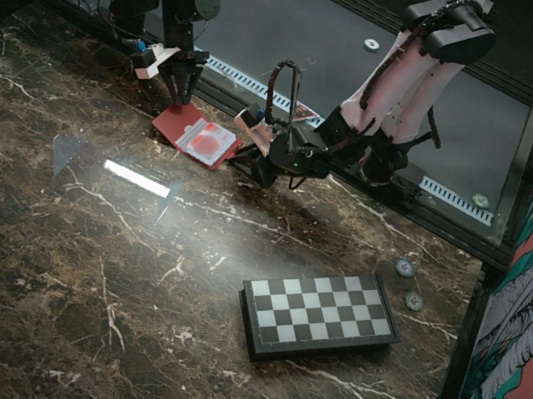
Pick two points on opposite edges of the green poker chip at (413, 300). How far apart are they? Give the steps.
Actual size: about 3.9 cm
Edge pixels: (406, 293), (422, 309)
Apparent size = sqrt((422 - 406)^2 + (309 - 293)^2) = 23 px
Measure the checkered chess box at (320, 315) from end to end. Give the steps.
Actual size: about 25.0 cm
Edge pixels: (243, 322), (391, 309)
Apparent size = sqrt((391 - 243)^2 + (322 - 309)^2) = 149 px
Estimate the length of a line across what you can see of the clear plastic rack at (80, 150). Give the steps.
Actual size: about 21.5 cm
Edge pixels: (52, 146), (170, 202)
Apparent size = sqrt((170 - 52)^2 + (202 - 146)^2) = 131 px
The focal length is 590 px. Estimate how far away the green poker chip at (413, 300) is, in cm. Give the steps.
Distance from the camera = focal length * actual size / apparent size = 590 * 3.9 / 23 = 100.0 cm
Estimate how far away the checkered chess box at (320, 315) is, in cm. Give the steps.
Distance from the camera = focal length * actual size / apparent size = 590 * 25.0 / 149 = 99.0 cm
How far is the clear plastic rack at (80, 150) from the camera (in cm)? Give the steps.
Distance from the camera = focal length * actual size / apparent size = 590 * 21.5 / 131 = 96.8 cm
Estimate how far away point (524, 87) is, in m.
1.564
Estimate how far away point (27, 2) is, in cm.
132.3
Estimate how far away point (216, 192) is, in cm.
110.7
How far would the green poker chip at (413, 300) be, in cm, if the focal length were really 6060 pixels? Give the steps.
Distance from the camera = focal length * actual size / apparent size = 6060 * 3.9 / 23 = 1027.6 cm
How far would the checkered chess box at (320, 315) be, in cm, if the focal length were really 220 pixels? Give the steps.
Distance from the camera = focal length * actual size / apparent size = 220 * 25.0 / 149 = 36.9 cm
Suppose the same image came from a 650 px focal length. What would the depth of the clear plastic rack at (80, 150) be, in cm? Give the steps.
Distance from the camera = focal length * actual size / apparent size = 650 * 21.5 / 131 = 106.7 cm
